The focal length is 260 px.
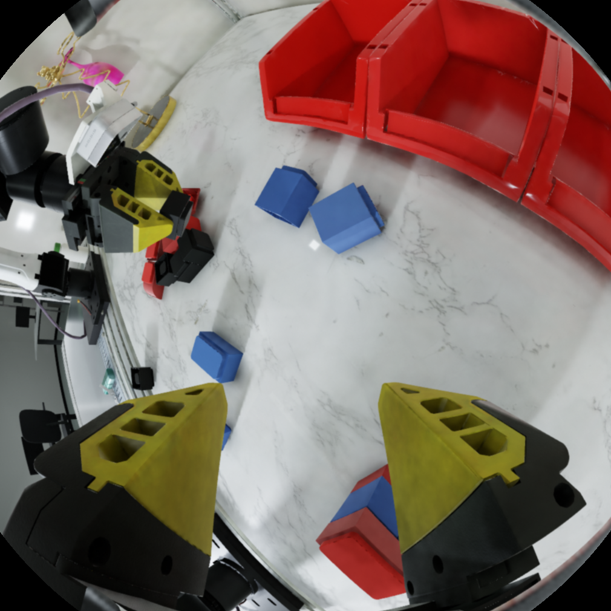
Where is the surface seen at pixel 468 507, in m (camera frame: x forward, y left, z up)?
(0.033, -0.032, -0.039)

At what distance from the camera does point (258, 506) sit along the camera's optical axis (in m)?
0.218

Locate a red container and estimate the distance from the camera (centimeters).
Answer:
(337, 39), 18.9 centimeters

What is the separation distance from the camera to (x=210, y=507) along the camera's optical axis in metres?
0.064

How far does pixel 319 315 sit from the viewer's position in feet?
0.677

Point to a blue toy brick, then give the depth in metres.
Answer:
[224,370], 0.225 metres

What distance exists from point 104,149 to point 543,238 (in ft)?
1.025

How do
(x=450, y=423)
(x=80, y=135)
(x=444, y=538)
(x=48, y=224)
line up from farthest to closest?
1. (x=48, y=224)
2. (x=80, y=135)
3. (x=450, y=423)
4. (x=444, y=538)

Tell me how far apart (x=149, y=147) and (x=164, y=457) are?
2.064ft

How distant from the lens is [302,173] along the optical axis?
0.193 m

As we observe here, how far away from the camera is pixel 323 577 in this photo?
0.173m

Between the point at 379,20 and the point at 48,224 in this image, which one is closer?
the point at 379,20

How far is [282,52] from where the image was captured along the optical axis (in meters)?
0.170

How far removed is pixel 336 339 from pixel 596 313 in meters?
0.208

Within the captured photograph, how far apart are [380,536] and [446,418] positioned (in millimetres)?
106

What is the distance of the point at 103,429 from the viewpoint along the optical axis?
4.6 centimetres

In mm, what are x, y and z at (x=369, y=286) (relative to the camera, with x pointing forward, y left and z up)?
(189, -47, 14)

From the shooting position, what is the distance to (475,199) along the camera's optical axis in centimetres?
15.4

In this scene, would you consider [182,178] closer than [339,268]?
No
